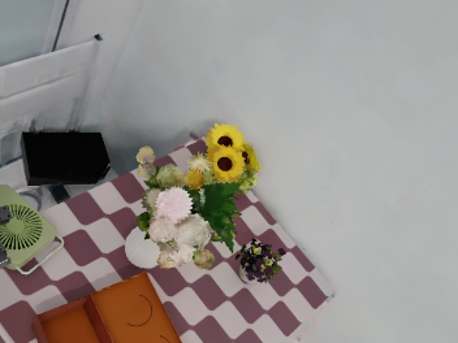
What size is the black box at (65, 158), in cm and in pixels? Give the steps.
True size ≈ 26.3 cm
Edge pixels: (22, 158), (108, 158)
Size in pixels = 108 - 22 = 86 px
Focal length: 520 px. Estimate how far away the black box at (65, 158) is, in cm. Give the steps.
Distance from the camera = focal length · true size / size in pixels = 520 · 26.3 / 86 = 159.0 cm
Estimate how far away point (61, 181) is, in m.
1.651
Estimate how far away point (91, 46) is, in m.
1.502
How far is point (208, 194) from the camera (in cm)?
110.7
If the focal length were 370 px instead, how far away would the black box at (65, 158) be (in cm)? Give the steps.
Distance from the camera = focal length · true size / size in pixels = 370 · 26.3 / 86 = 113.2 cm
